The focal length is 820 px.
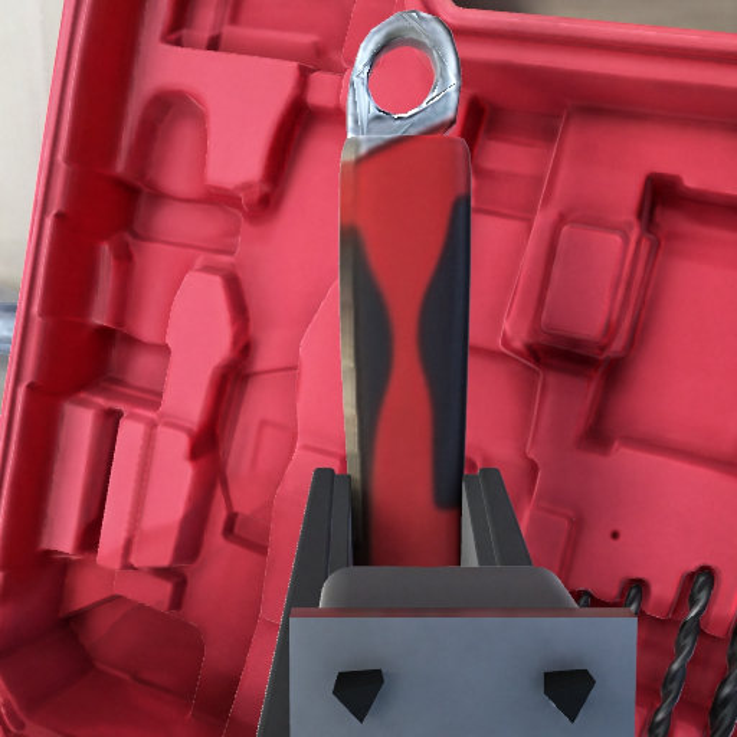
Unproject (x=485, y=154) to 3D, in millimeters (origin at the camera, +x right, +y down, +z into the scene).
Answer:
(33, -60, 230)

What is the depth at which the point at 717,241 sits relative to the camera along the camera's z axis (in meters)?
0.213

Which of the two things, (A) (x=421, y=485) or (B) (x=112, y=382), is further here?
(B) (x=112, y=382)

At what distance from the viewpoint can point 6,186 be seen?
0.301 meters

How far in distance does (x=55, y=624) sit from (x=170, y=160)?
0.531 feet

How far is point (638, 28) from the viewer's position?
0.188 m

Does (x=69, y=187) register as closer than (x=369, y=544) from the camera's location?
No

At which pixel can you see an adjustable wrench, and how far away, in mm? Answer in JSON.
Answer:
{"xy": [409, 376], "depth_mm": 154}

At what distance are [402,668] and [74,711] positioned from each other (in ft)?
0.781

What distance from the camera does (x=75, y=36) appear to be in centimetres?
23.8

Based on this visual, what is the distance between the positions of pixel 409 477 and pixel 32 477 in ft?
0.501

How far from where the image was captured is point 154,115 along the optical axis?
25.9cm

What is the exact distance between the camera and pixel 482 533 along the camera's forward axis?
0.142m

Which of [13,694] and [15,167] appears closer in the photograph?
[13,694]

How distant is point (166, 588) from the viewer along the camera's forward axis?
262 mm

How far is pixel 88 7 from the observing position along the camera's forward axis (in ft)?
0.772

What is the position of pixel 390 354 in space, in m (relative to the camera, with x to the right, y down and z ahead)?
(0.004, -0.003, 0.154)

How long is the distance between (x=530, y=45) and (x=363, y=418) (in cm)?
10.4
